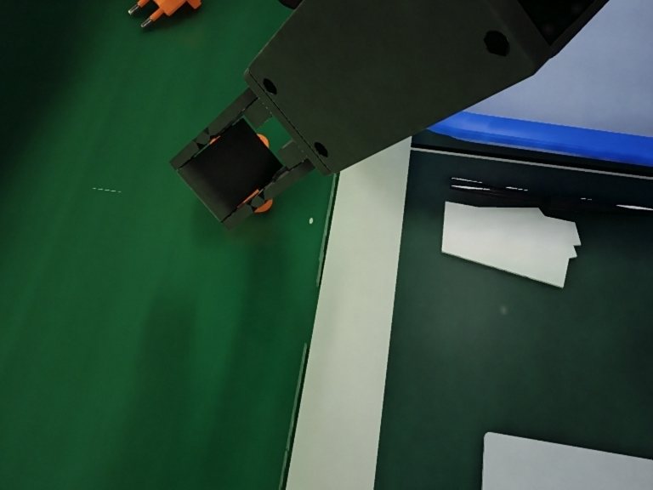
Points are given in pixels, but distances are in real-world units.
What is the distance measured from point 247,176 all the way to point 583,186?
23.5 cm

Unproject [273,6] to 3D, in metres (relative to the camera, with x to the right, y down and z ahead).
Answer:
(-0.038, -0.173, 0.469)

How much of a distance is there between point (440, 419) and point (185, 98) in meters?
0.26

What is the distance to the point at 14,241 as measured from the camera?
14.61 inches

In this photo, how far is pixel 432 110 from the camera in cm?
14.2

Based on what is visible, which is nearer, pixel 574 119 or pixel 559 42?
pixel 559 42

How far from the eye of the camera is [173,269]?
363 mm

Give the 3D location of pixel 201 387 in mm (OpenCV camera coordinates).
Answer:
(-64, 72, 330)

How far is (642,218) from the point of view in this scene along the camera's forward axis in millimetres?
377

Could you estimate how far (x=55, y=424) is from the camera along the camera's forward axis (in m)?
0.32

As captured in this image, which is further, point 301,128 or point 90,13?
point 90,13

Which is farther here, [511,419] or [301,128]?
[511,419]

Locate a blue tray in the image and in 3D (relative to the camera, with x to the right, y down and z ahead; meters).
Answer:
(587, 140), at (0.139, -0.055, 0.344)

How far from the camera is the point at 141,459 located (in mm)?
312

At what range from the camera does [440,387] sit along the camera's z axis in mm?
327

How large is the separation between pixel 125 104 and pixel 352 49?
311mm

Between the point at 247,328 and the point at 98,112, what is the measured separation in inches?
7.19

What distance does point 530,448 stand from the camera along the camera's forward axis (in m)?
0.31
